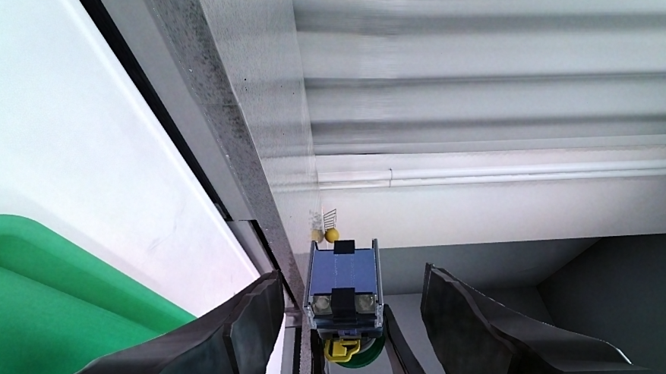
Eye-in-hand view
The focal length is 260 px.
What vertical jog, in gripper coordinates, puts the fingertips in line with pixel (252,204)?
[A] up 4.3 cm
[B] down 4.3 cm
B
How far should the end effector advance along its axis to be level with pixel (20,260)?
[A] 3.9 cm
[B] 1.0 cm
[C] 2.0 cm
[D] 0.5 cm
A
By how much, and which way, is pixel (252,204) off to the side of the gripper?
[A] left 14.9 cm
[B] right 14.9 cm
A
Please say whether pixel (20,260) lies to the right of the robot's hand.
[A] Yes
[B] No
B
